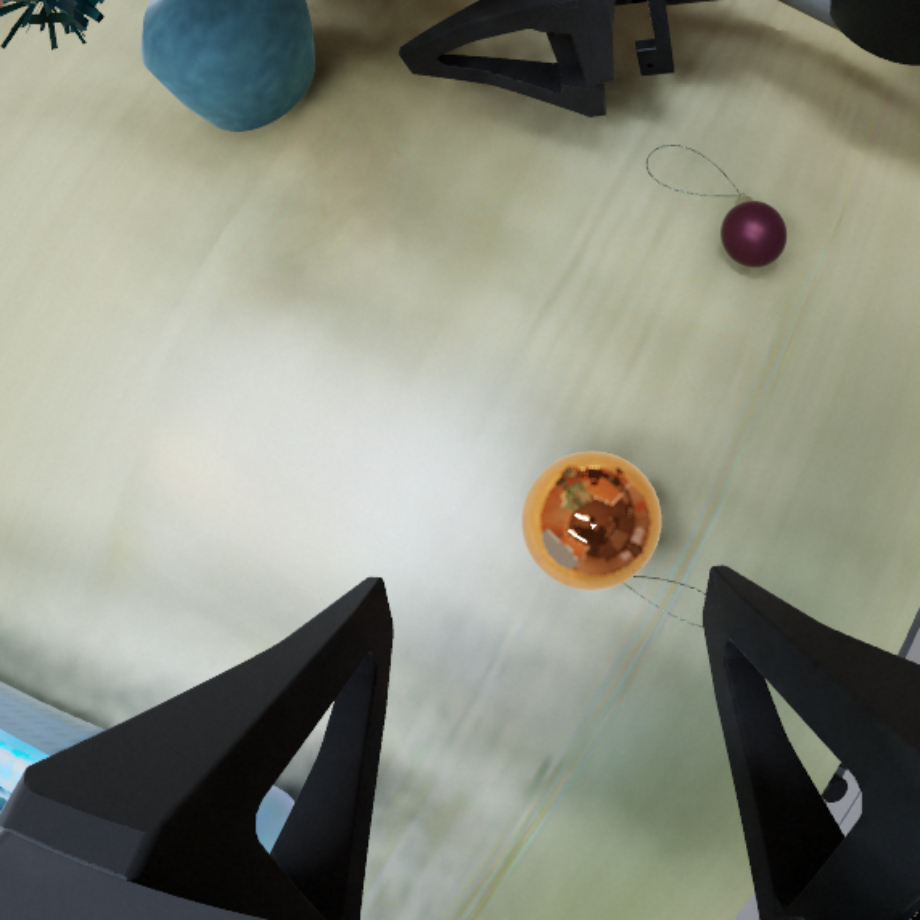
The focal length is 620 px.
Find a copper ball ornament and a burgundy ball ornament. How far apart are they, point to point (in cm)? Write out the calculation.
Copper ball ornament: pixel (610, 533), depth ≈ 17.7 cm
Burgundy ball ornament: pixel (753, 227), depth ≈ 22.0 cm
Offset in the image plane ≈ 12.1 cm
Depth offset = 22.0 − 17.7 = 4.3 cm
Straight-line distance = √(offset in the image plane² + depth offset²) = √(12.1² + 4.3²) = 12.8 cm
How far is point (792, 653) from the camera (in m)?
0.071
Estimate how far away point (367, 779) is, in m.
0.086
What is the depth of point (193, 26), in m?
0.190
